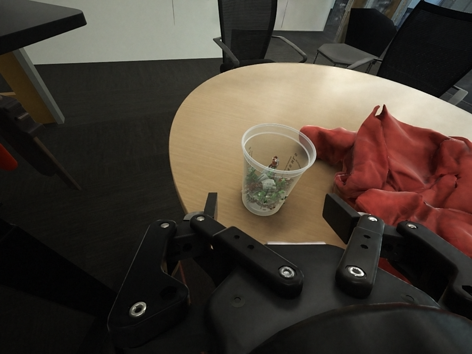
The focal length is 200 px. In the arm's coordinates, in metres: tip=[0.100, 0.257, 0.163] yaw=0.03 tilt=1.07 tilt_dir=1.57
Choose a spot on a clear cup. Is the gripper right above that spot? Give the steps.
Clear cup: pixel (267, 145)
Going straight down, the gripper lands at: (247, 253)
Error right in the picture ≈ 0.026 m
Error up in the picture ≈ 0.130 m
Picture right, in the arm's axes = (cos(yaw), sin(yaw)) = (cos(0.03), sin(0.03)) = (1.000, 0.030)
Picture up, in the arm's axes = (-sin(yaw), cos(yaw)) = (-0.030, 1.000)
Move = error right * picture right + error up * picture up = 0.026 * (1.000, 0.030) + 0.130 * (-0.030, 1.000) = (0.022, 0.131) m
Goal = tip + move = (0.100, 0.257) + (0.022, 0.131) = (0.122, 0.388) m
Distance to move = sqrt(0.022^2 + 0.131^2) = 0.133 m
Lined up (within 0.02 m)? 0.133 >= 0.02, so no
